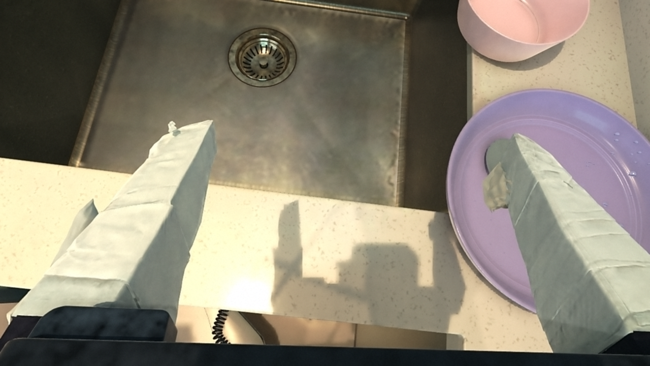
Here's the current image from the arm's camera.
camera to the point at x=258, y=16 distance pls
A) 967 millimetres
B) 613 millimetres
B) 613 millimetres

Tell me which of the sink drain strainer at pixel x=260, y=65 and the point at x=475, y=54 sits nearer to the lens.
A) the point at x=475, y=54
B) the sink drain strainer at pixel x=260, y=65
A) the point at x=475, y=54

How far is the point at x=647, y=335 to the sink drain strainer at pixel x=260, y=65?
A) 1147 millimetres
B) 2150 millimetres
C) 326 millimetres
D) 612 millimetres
D) 612 millimetres

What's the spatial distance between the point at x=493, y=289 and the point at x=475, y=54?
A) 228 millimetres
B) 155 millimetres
A) 228 millimetres

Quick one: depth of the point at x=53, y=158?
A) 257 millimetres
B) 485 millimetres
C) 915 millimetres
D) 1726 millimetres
B) 485 millimetres

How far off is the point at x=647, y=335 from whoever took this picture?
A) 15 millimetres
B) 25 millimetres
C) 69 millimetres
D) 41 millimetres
C) 69 millimetres

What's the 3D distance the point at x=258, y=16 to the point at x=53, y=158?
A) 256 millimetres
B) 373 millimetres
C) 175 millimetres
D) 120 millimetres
B) 373 millimetres

